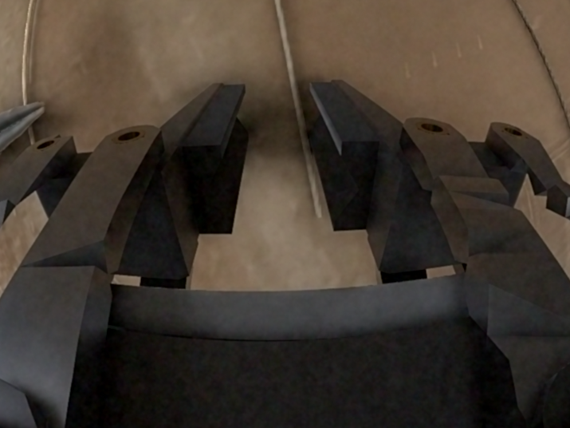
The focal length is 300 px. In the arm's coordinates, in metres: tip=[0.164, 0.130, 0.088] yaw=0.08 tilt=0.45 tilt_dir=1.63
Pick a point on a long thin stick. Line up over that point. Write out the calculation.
Long thin stick: pixel (518, 7)
Where the gripper would land: (278, 115)
Offset right in the picture ≈ 0.131 m
Offset up in the picture ≈ 0.064 m
Picture right, in the arm's axes = (cos(yaw), sin(yaw)) = (cos(0.08), sin(0.08)) = (0.997, 0.080)
Picture up, in the arm's axes = (-sin(yaw), cos(yaw)) = (-0.080, 0.997)
Move = offset right · picture right + offset up · picture up = 0.131 · (0.997, 0.080) + 0.064 · (-0.080, 0.997) = (0.125, 0.074) m
New position = tip + move = (0.164, 0.130) + (0.125, 0.074) = (0.289, 0.204) m
Length of the move = √(0.125² + 0.074²) = 0.145 m
Already lined up (within 0.02 m)? 0.145 ≥ 0.02, so no
